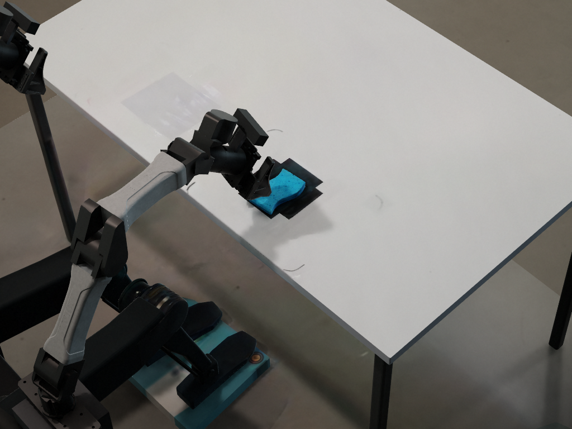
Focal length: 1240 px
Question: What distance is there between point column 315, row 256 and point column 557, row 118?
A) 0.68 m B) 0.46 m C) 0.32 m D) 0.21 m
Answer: A

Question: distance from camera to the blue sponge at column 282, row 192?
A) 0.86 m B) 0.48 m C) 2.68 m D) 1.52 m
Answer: C

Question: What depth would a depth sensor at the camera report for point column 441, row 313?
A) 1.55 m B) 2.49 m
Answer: B

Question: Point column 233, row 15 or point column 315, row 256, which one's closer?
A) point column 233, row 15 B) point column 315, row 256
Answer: B

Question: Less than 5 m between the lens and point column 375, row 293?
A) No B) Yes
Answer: B

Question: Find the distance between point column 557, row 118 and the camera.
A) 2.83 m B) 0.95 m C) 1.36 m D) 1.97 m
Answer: A

